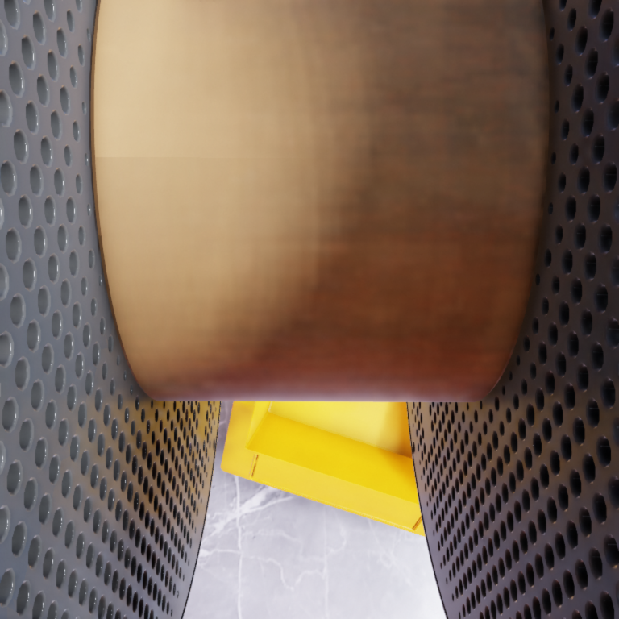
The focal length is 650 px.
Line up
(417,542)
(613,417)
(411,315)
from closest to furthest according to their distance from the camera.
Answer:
(613,417)
(411,315)
(417,542)

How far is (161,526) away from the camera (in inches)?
5.06

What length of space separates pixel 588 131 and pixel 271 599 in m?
0.343

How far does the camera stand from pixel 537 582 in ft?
0.298

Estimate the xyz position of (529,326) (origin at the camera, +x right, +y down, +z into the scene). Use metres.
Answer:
(0.032, 0.002, 0.094)

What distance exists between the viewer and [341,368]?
10.4 cm

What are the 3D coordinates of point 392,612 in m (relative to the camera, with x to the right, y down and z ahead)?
(0.046, 0.169, 0.363)

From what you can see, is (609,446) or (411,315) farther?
(411,315)

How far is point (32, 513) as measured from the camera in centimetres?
6.9

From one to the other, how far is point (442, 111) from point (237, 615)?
0.343m

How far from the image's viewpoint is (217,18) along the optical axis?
8.7 centimetres

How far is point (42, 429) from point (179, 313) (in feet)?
0.094

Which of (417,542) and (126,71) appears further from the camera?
(417,542)

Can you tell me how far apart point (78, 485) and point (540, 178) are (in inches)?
2.83

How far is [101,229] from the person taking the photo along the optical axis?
8.8 centimetres

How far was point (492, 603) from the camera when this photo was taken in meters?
0.114

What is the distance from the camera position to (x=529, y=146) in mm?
86

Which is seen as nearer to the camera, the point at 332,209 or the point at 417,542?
the point at 332,209

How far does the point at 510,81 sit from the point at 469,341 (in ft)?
0.121

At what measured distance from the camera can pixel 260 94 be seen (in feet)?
0.280

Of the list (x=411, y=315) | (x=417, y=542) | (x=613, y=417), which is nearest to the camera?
(x=613, y=417)

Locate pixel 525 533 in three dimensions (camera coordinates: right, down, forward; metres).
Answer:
(0.032, 0.034, 0.097)

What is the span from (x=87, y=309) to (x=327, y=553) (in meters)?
0.314
